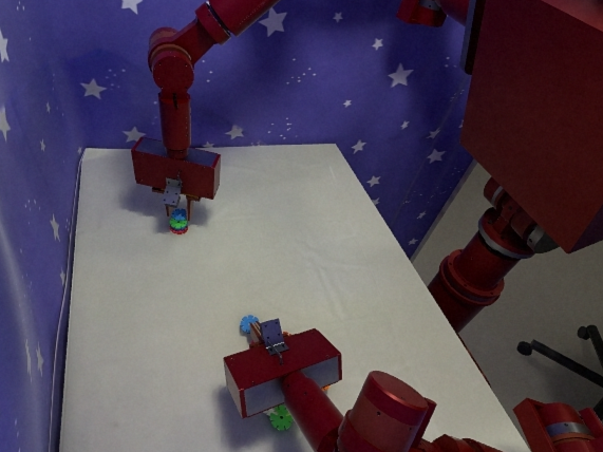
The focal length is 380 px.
From the viewpoint of this photo, pixel (585,195) is 49.9 cm away.
Of pixel (381,328) and pixel (470,301), the camera is closer to pixel (381,328).
Behind pixel (180,76), at a greater camera distance, sits pixel (437,231), by 151.0 cm.
The camera is separated from pixel (237,147) by 98.8 cm.
The segment joining pixel (180,76) and pixel (585,195) has a length of 57.9 cm.
